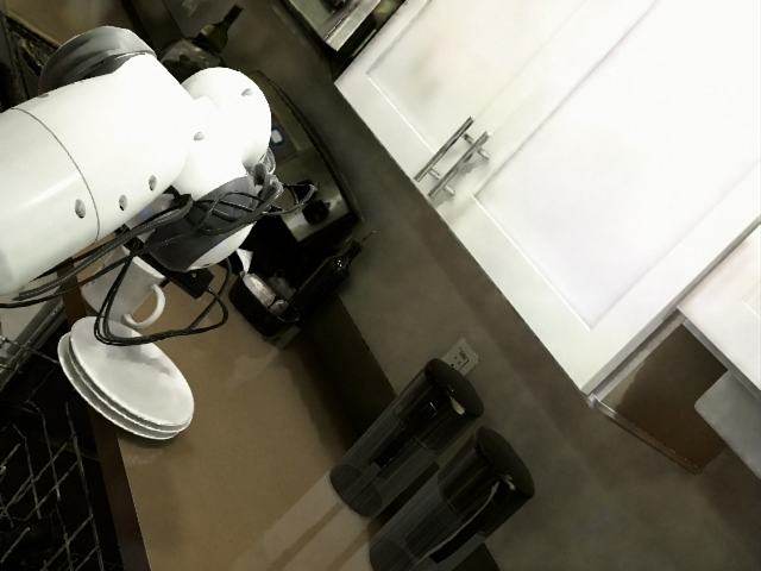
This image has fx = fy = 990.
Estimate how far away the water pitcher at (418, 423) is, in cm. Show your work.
Actual size: about 28.7 cm
Edges: (343, 499), (466, 377)
Size in the image = sqrt((466 - 343)^2 + (499 - 377)^2) = 173 px
Distance from the camera = focal length * actual size / size in the image = 990 * 28.7 / 173 = 164.2 cm
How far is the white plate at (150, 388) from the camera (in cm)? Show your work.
Actual size: about 20.2 cm
Edges: (74, 323), (190, 419)
Size in the image = sqrt((190 - 74)^2 + (419 - 323)^2) = 151 px
Distance from the camera = focal length * actual size / size in the image = 990 * 20.2 / 151 = 132.4 cm
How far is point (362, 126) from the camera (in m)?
2.33
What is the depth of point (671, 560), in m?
1.38
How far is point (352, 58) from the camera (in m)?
1.90
